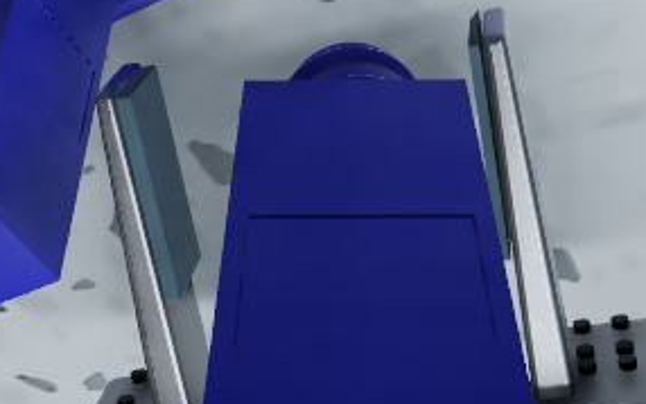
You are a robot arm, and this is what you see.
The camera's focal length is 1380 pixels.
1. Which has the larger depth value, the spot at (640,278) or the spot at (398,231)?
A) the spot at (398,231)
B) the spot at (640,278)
B
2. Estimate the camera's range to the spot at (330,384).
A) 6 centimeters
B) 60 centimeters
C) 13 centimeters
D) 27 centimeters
C
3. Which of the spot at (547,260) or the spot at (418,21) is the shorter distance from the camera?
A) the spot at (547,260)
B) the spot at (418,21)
A
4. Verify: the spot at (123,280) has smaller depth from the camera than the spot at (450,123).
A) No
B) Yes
A
